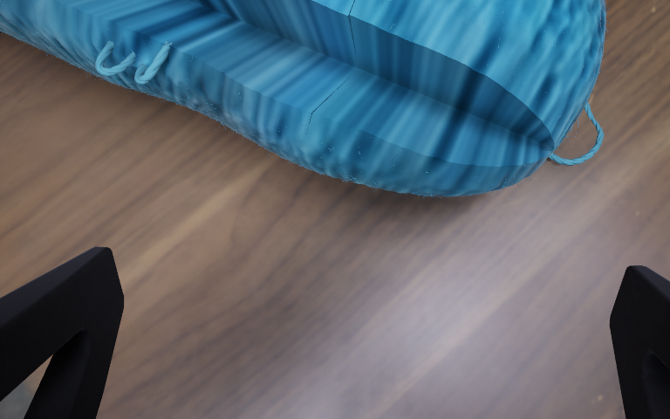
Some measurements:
The camera is separated from pixel 57,208 by 0.284m.
Of pixel 221,21 and pixel 159,206, the lower depth value goes to pixel 221,21.
Along the camera's viewing axis, pixel 44,85 is 0.295m out.
The distance from the camera to pixel 371,60 is 0.221m.
In camera coordinates, pixel 618,132 has a depth of 0.280m.
Pixel 356,326 has a depth from the camera of 0.269m.
In the real scene, pixel 356,326 and pixel 618,132 are separated by 0.136m, point to point.
